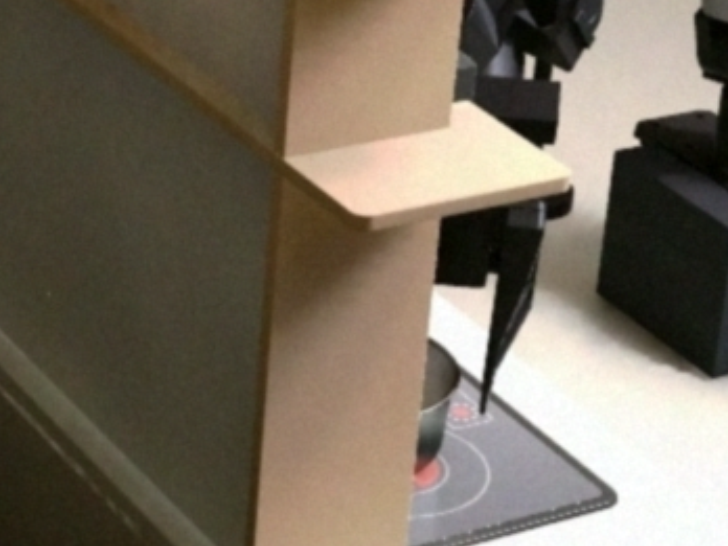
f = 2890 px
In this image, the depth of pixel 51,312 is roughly 1.68 meters.
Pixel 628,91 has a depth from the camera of 2.46 meters.
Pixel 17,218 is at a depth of 1.70 meters.
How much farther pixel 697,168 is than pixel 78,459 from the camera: 0.40 meters.
